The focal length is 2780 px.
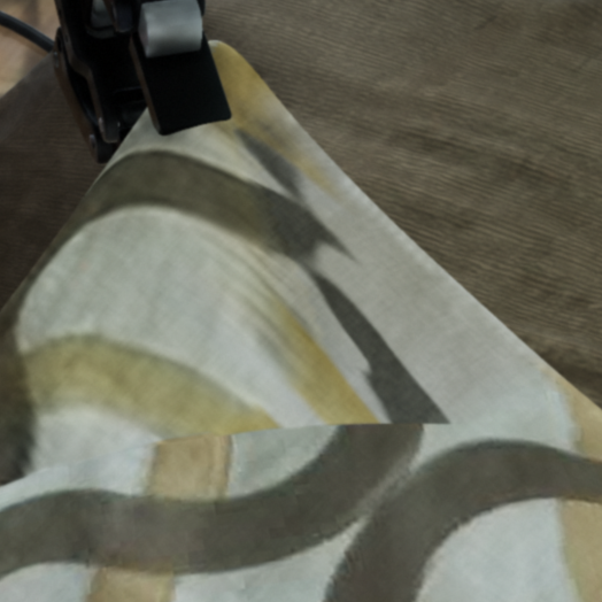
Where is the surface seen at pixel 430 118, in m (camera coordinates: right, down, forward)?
(0.061, -0.085, 1.303)

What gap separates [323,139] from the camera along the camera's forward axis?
129.1 cm

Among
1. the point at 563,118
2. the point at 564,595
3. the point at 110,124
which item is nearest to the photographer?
the point at 564,595

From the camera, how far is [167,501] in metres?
0.70

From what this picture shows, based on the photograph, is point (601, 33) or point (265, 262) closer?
point (265, 262)

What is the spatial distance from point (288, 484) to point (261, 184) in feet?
0.39

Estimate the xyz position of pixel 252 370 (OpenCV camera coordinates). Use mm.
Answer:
(-13, 18, 729)

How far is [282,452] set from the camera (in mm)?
709

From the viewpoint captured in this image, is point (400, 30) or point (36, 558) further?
point (400, 30)

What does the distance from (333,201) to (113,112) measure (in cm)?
10.3

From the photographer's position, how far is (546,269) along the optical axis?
1.22 metres

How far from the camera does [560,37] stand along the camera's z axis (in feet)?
4.53

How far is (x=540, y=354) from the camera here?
1.17 m

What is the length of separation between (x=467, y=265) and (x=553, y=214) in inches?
2.17

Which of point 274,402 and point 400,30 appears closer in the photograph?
point 274,402

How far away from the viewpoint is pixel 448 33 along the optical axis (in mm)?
1370

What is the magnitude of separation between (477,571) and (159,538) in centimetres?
7.9

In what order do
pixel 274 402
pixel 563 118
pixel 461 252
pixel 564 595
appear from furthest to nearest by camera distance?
pixel 563 118 → pixel 461 252 → pixel 274 402 → pixel 564 595

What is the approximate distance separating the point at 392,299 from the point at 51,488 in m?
0.12

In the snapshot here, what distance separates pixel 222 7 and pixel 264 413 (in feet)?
2.25

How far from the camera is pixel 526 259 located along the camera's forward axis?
4.016 feet

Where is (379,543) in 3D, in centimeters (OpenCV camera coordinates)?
(2.0, 6.0, 68.9)

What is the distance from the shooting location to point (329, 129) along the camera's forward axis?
51.14 inches
